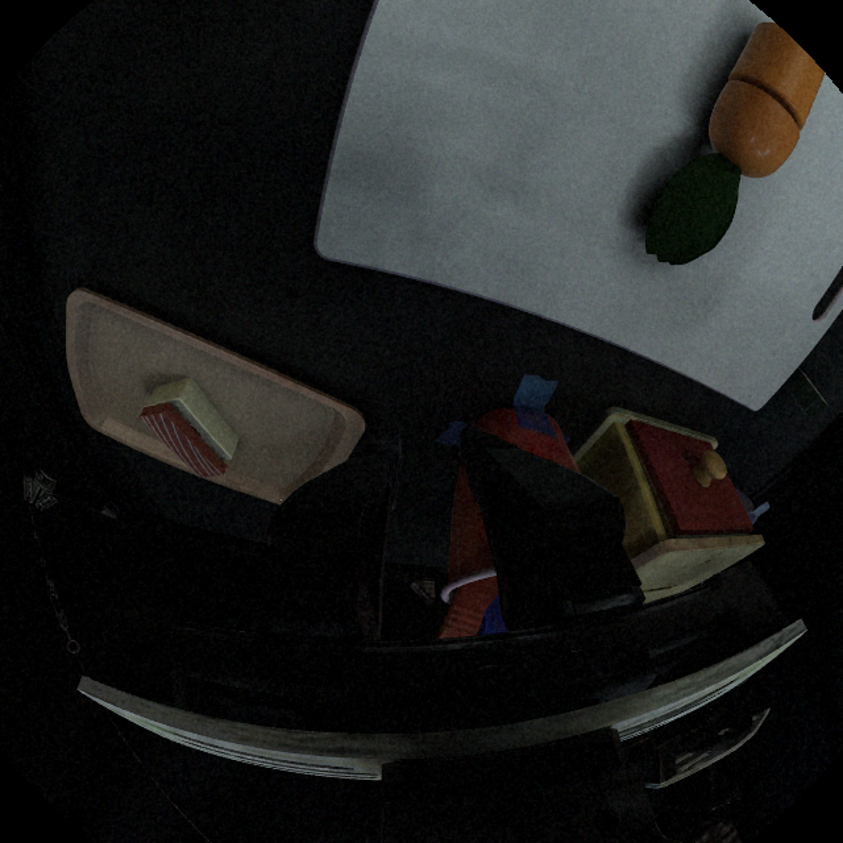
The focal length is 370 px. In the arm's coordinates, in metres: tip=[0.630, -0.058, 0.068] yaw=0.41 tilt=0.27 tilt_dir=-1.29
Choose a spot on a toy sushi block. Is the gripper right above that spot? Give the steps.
Toy sushi block: pixel (181, 398)
Spot straight below the gripper: (426, 338)
Gap right in the image ≈ -0.150 m
Gap up in the image ≈ -0.020 m
Image right, in the arm's axes = (cos(yaw), sin(yaw)) = (cos(0.41), sin(0.41)) = (0.917, 0.399)
Image up, in the arm's axes = (-sin(yaw), cos(yaw)) = (-0.399, 0.917)
Move = gap right × image right + gap up × image up = -0.150 × (0.917, 0.399) + (-0.020) × (-0.399, 0.917) = (-0.130, -0.078) m
Target = tip + move = (0.630, -0.058) + (-0.130, -0.078) = (0.500, -0.136) m
Length of the move = √((-0.130)² + (-0.078)²) = 0.152 m
Lined up (within 0.02 m)? 0.152 ≥ 0.02, so no
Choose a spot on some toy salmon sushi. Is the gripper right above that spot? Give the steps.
Toy salmon sushi: pixel (169, 432)
Spot straight below the gripper: (426, 338)
Gap right in the image ≈ -0.164 m
Gap up in the image ≈ -0.038 m
Image right, in the arm's axes = (cos(yaw), sin(yaw)) = (cos(0.41), sin(0.41)) = (0.917, 0.399)
Image up, in the arm's axes = (-sin(yaw), cos(yaw)) = (-0.399, 0.917)
Move = gap right × image right + gap up × image up = -0.164 × (0.917, 0.399) + (-0.038) × (-0.399, 0.917) = (-0.135, -0.100) m
Target = tip + move = (0.630, -0.058) + (-0.135, -0.100) = (0.495, -0.158) m
Length of the move = √((-0.135)² + (-0.100)²) = 0.168 m
Lined up (within 0.02 m)? 0.168 ≥ 0.02, so no
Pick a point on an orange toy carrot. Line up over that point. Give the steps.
Orange toy carrot: pixel (698, 186)
Spot straight below the gripper: (426, 338)
Gap right in the image ≈ 0.108 m
Gap up in the image ≈ 0.106 m
Image right, in the arm's axes = (cos(yaw), sin(yaw)) = (cos(0.41), sin(0.41)) = (0.917, 0.399)
Image up, in the arm's axes = (-sin(yaw), cos(yaw)) = (-0.399, 0.917)
Move = gap right × image right + gap up × image up = 0.108 × (0.917, 0.399) + 0.106 × (-0.399, 0.917) = (0.057, 0.140) m
Target = tip + move = (0.630, -0.058) + (0.057, 0.140) = (0.687, 0.082) m
Length of the move = √(0.057² + 0.140²) = 0.151 m
Lined up before moving (within 0.02 m)? 0.151 ≥ 0.02, so no
